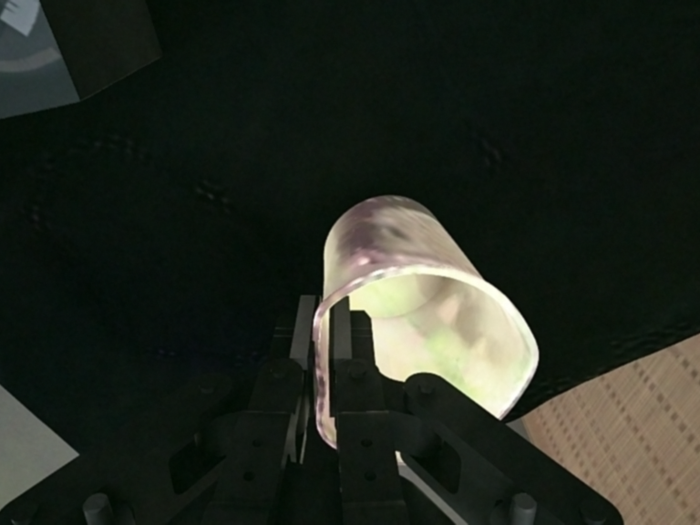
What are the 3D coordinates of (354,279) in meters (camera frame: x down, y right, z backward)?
(0.005, 0.001, -0.166)

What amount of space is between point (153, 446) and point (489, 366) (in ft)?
0.38

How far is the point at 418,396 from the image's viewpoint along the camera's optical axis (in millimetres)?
142

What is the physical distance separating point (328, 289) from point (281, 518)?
0.248 ft

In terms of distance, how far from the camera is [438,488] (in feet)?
0.47

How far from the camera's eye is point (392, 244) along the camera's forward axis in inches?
7.10

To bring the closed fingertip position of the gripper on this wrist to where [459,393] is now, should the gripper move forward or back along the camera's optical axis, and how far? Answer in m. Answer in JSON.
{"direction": "back", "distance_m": 0.046}

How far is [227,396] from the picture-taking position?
14.3 centimetres

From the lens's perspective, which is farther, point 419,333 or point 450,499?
point 419,333

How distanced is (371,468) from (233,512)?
2.9cm

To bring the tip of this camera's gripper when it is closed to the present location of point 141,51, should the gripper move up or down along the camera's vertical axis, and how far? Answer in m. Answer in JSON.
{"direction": "up", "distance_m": 0.102}

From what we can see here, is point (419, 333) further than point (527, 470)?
Yes

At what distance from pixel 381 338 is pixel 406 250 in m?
0.07

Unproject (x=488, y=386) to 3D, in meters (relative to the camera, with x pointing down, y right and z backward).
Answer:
(0.043, 0.048, -0.194)

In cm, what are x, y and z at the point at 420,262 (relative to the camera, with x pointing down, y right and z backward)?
(0.0, 2.1, -16.6)

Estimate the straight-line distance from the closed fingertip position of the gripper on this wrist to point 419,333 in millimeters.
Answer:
62

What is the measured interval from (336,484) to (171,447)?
4.1cm

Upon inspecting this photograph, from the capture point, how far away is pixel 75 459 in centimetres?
12.4

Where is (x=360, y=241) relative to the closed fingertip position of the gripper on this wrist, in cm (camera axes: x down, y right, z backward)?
(-3.0, 1.2, -0.4)

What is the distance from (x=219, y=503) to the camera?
0.350 ft

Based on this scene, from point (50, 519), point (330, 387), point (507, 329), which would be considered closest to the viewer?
point (50, 519)

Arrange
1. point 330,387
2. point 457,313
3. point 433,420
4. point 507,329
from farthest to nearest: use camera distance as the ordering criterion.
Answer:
1. point 457,313
2. point 507,329
3. point 330,387
4. point 433,420

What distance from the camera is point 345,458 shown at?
11.8cm

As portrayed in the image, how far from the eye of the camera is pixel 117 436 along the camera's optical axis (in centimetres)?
13.0

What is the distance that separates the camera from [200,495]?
4.65 inches

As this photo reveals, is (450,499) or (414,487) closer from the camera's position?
(414,487)
